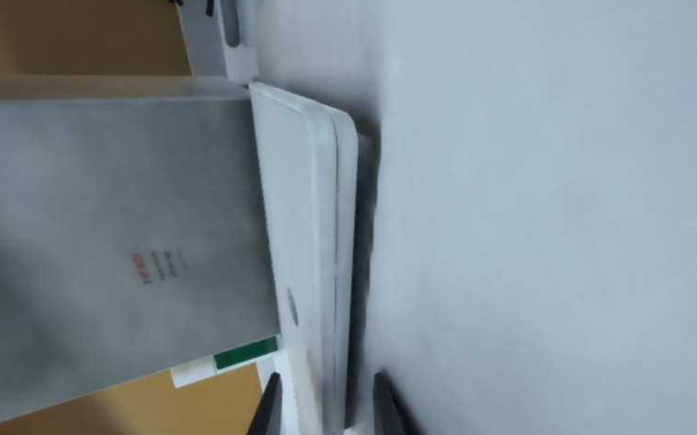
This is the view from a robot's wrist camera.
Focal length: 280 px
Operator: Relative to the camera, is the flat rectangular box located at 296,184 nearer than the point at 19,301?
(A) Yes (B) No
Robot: (A)
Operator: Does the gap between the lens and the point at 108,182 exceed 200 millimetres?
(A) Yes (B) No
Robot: (B)
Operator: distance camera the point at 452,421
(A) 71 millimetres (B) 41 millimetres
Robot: (A)
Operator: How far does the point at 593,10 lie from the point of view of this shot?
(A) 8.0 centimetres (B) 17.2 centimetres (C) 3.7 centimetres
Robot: (C)
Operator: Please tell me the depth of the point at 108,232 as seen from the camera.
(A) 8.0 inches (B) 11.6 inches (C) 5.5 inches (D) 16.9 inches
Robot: (C)
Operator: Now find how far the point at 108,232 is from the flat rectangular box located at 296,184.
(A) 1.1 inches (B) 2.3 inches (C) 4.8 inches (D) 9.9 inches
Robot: (C)
